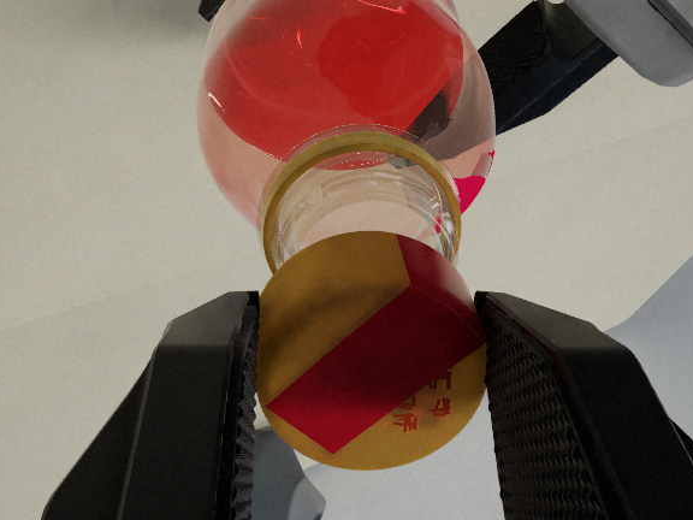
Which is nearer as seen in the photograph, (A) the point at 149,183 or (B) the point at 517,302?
(B) the point at 517,302

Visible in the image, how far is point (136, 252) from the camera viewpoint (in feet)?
1.119

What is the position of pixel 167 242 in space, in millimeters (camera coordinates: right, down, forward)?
(-74, -7, 348)

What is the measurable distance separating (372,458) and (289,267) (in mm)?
26

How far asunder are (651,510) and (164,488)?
0.035 meters

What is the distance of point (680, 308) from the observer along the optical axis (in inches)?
41.82

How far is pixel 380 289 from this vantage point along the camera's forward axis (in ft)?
0.319

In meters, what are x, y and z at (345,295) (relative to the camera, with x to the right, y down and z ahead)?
(0.000, 0.004, 0.097)

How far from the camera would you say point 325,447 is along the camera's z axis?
106 millimetres

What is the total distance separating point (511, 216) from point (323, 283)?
0.448 meters

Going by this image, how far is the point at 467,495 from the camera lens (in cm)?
82.7

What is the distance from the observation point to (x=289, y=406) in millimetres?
103

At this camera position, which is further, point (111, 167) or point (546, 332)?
point (111, 167)

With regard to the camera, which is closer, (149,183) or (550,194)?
(149,183)

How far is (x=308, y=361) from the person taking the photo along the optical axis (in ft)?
0.330

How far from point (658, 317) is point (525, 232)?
54.5 cm

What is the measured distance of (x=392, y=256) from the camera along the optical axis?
102mm

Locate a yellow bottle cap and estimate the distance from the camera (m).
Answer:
(329,340), 0.099 m
